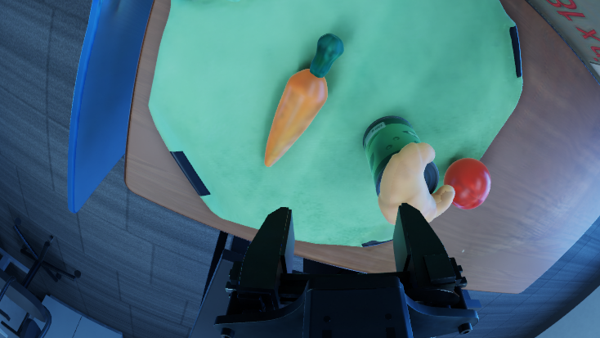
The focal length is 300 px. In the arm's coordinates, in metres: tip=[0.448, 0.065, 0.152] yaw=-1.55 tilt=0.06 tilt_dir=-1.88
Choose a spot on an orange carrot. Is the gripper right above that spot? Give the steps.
Orange carrot: pixel (301, 96)
Where the gripper would land: (331, 125)
Offset right in the image: about -0.022 m
Offset up in the image: about 0.038 m
Image right, in the arm's axes = (cos(yaw), sin(yaw)) = (cos(-1.55), sin(-1.55)) = (0.021, -1.000)
Image up, in the arm's axes = (-sin(yaw), cos(yaw)) = (1.000, 0.021)
Move = offset right * image right + offset up * image up = -0.022 * (0.021, -1.000) + 0.038 * (1.000, 0.021) = (0.038, 0.023) m
Target = tip + move = (0.448, 0.065) + (0.038, 0.023) = (0.486, 0.088) m
Distance to move = sqrt(0.038^2 + 0.023^2) = 0.044 m
Lined up (within 0.02 m)? 0.044 >= 0.02, so no
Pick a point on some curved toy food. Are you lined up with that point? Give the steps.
Curved toy food: pixel (409, 189)
Where the gripper would land: (331, 125)
Offset right in the image: about 0.040 m
Offset up in the image: about 0.000 m
Image right, in the arm's axes = (cos(yaw), sin(yaw)) = (cos(-1.55), sin(-1.55)) = (0.021, -1.000)
Image up, in the arm's axes = (-sin(yaw), cos(yaw)) = (1.000, 0.021)
Move = offset right * image right + offset up * image up = 0.040 * (0.021, -1.000) + 0.000 * (1.000, 0.021) = (0.001, -0.040) m
Target = tip + move = (0.448, 0.065) + (0.001, -0.040) = (0.449, 0.025) m
Distance to move = sqrt(0.001^2 + (-0.040)^2) = 0.040 m
Lined up (within 0.02 m)? 0.040 >= 0.02, so no
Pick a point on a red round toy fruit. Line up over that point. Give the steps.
Red round toy fruit: pixel (472, 194)
Where the gripper would land: (331, 125)
Offset right in the image: about 0.115 m
Offset up in the image: about -0.045 m
Image right, in the arm's axes = (cos(yaw), sin(yaw)) = (cos(-1.55), sin(-1.55)) = (0.021, -1.000)
Image up, in the arm's axes = (-sin(yaw), cos(yaw)) = (1.000, 0.021)
Move = offset right * image right + offset up * image up = 0.115 * (0.021, -1.000) + (-0.045) * (1.000, 0.021) = (-0.043, -0.116) m
Target = tip + move = (0.448, 0.065) + (-0.043, -0.116) = (0.405, -0.051) m
Distance to move = sqrt((-0.043)^2 + (-0.116)^2) = 0.124 m
Lined up before moving (within 0.02 m)? 0.124 >= 0.02, so no
